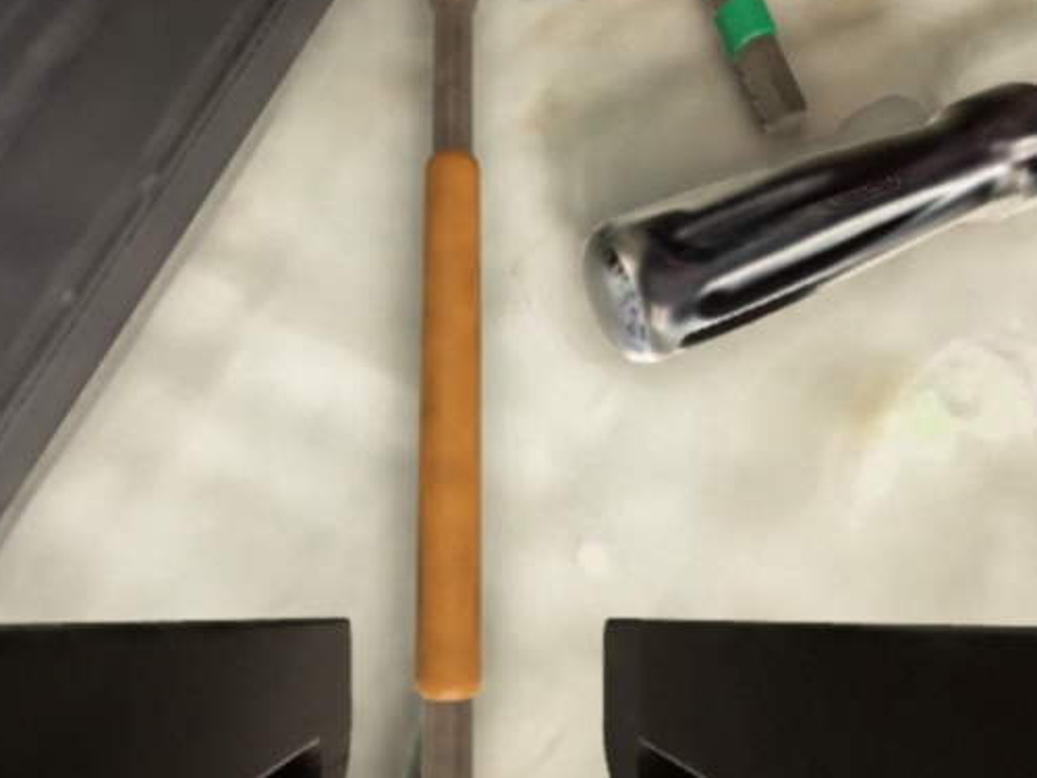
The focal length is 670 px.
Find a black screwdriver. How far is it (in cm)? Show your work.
Position in the image: (926, 173)
Edge pixels: (842, 145), (883, 259)
Size in pixels = sqrt((883 - 842)**2 + (259 - 145)**2) = 121 px
True size ~ 2.2 cm
Depth = focal length * true size / size in pixels = 670 * 2.2 / 121 = 12.2 cm
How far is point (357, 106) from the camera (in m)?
0.145
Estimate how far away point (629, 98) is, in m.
0.145
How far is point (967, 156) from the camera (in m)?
0.117
